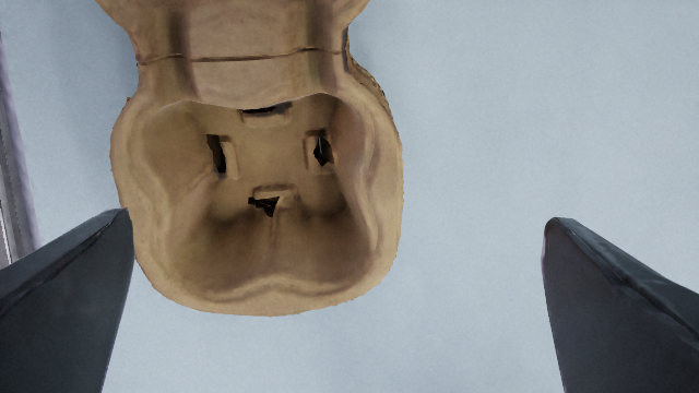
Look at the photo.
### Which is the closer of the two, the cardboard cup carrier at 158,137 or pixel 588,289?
pixel 588,289

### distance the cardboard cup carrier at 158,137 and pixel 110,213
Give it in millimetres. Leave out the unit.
129

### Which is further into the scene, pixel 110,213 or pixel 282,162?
pixel 282,162

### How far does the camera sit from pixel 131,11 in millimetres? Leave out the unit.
241

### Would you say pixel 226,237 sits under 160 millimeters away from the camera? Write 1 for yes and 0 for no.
0

